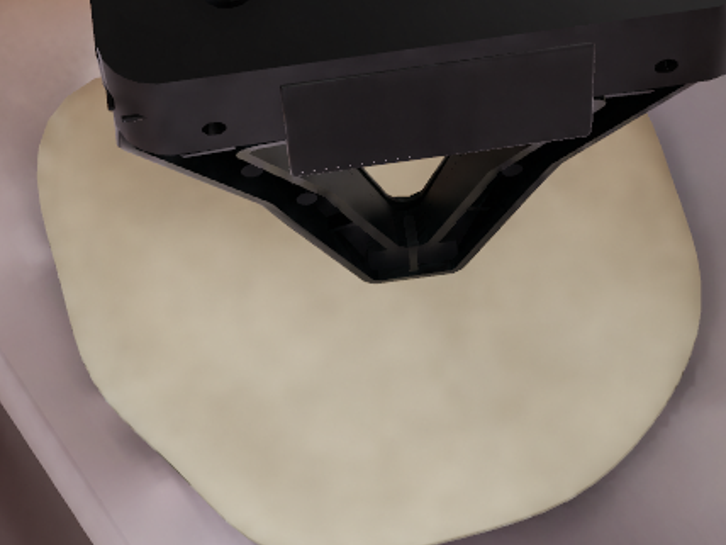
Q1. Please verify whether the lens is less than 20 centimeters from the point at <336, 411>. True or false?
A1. False

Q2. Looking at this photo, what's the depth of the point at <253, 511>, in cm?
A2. 42.7 centimeters

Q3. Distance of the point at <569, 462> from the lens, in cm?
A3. 42.7 centimeters

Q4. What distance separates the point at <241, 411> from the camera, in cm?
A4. 43.6 centimeters

